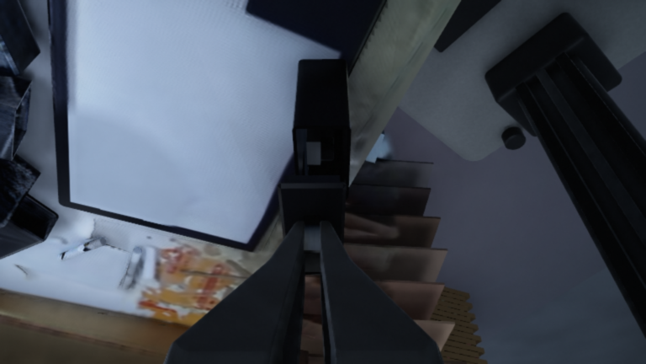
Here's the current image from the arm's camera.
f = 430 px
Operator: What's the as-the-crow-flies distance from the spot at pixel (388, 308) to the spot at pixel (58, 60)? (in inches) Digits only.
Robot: 7.7
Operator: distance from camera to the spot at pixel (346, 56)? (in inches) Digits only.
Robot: 7.9
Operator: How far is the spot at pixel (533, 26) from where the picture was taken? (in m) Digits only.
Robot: 0.708
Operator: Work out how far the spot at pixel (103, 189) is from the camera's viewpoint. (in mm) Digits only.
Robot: 265
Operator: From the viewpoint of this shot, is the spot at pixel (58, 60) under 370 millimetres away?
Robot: yes
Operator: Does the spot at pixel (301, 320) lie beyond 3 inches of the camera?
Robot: yes
